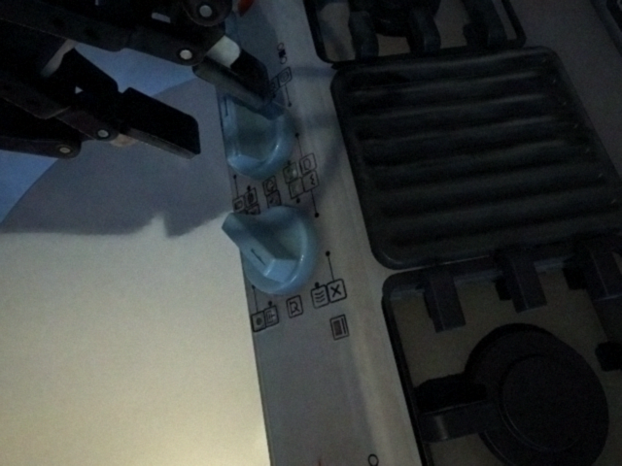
1. Is the spot at pixel <297, 382> less than 9.1 cm away from where the picture was taken? (yes/no)
No.
2. What distance separates the spot at pixel <0, 313> from the camera in centimetres? Tell me briefly.
Roughly 51.9 cm from the viewpoint.
3. Between the spot at pixel <46, 178> and the spot at pixel <496, 236>, which is nearer the lens? Answer in a sentence.
The spot at pixel <496, 236> is the nearer one.
4. The spot at pixel <196, 460> is how far from the camera in centimetres? Answer in a sentence.
I'd say 47.7 cm.
5. depth of the spot at pixel <367, 398>
In centimetres, please. Tell me briefly.
16.9 cm from the camera.
6. depth of the spot at pixel <568, 347>
In centimetres, please. Answer in a sentence.
The depth is 18.9 cm.
